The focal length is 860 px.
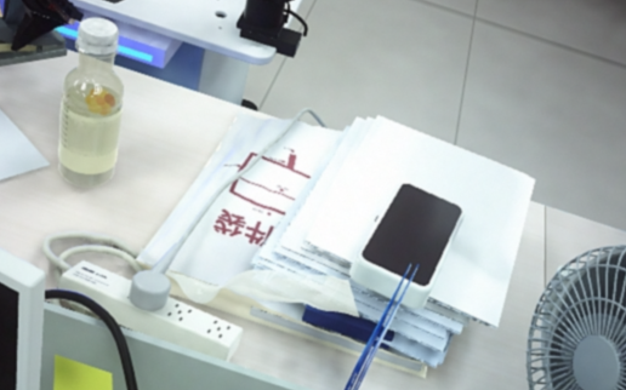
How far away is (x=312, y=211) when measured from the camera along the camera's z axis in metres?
0.954

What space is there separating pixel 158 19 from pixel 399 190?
59.3 centimetres

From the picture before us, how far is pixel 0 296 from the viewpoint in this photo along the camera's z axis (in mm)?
317

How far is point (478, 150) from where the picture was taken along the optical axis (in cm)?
268.5

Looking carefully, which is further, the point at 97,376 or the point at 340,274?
the point at 340,274

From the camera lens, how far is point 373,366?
0.903 metres

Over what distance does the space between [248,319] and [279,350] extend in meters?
0.050

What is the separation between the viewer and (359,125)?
3.680 feet

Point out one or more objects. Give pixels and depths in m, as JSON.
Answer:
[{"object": "clear bottle", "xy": [96, 82], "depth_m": 0.929}]

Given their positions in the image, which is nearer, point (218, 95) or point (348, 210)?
point (348, 210)

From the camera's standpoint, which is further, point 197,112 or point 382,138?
point 197,112

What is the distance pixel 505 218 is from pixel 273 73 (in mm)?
1810

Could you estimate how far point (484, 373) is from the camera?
93.3 centimetres

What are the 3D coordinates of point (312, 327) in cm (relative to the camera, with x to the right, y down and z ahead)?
(-0.1, 13.9, 90.0)

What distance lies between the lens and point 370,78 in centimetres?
287.1

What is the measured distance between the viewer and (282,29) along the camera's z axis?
1387 mm

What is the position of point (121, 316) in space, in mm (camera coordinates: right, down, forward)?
(-184, 117, 827)

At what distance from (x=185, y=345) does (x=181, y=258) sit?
0.117m
